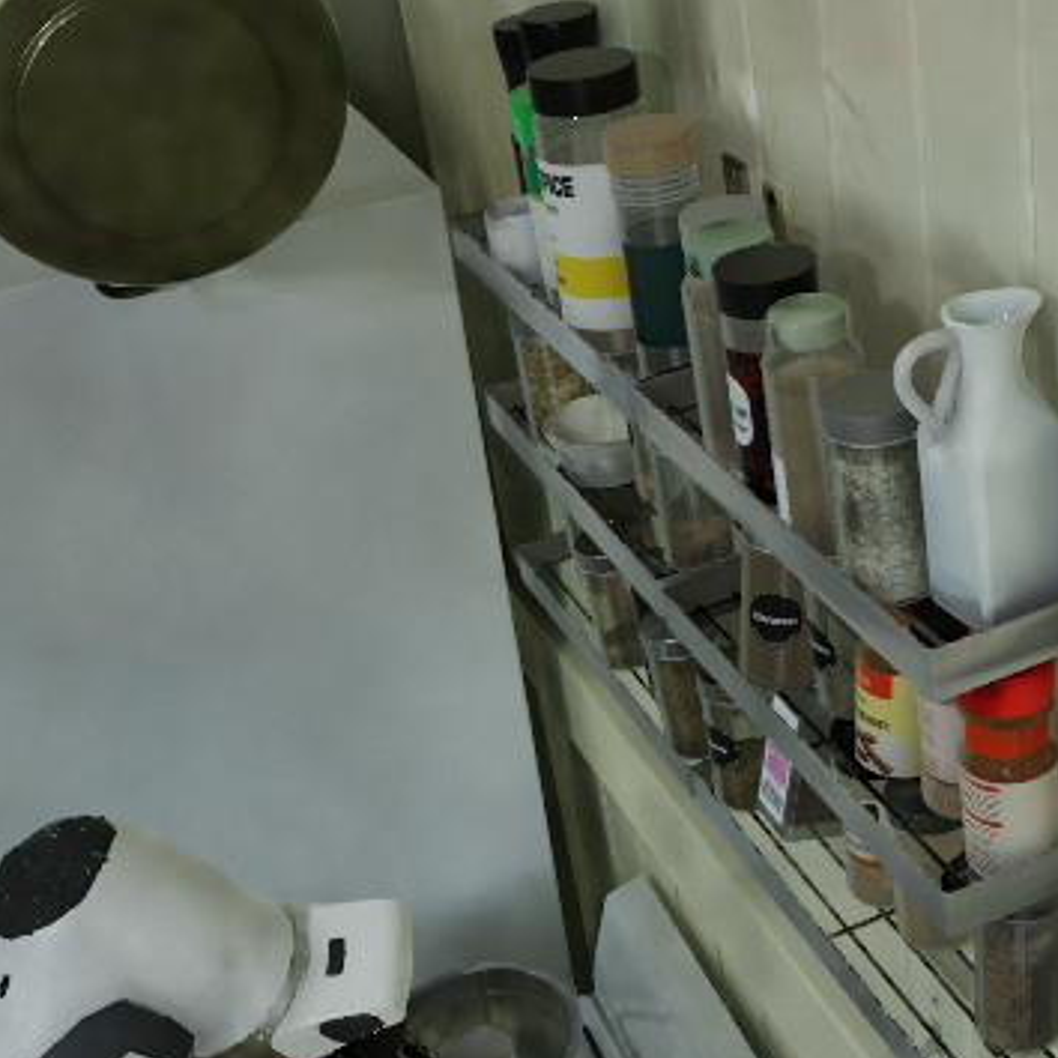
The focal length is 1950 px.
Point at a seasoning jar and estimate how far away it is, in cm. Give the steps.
Pixel: (880, 545)
Edges: (833, 524), (923, 516)
Size in pixels = √((923 - 833)² + (524 - 516)²) = 90 px
Physical size ≈ 3.8 cm
Distance from the camera = focal length × physical size / size in pixels = 1950 × 3.8 / 90 = 82.3 cm
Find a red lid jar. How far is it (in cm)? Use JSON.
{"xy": [1023, 772], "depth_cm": 83.5}
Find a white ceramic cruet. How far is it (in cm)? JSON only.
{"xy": [981, 539], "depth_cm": 77.6}
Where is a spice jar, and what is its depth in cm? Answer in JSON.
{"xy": [1002, 975], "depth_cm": 91.8}
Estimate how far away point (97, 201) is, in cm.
110.8
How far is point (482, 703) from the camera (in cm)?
161.5
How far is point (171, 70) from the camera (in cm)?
107.8
